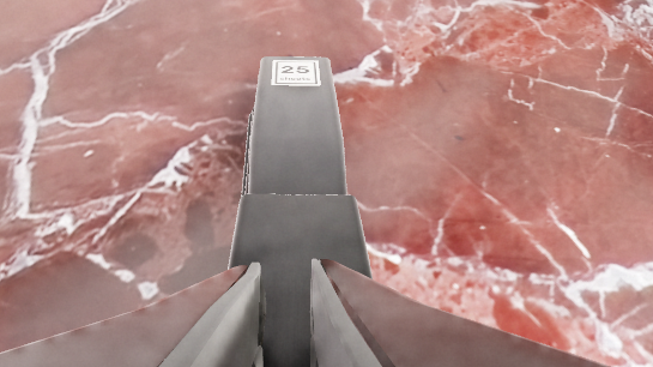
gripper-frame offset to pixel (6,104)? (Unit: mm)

Pixel (6,104) is 113 millimetres to the left, 5 millimetres up and 141 millimetres forward.

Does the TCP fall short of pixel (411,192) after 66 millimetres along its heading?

yes

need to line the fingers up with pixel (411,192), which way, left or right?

Right, that's it.

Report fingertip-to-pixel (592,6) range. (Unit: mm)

The gap is 240 millimetres.

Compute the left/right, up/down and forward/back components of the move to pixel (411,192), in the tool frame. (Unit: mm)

The fingertips will meet pixel (411,192) after a gripper-frame move of 44 millimetres to the right, 20 millimetres down and 107 millimetres forward.

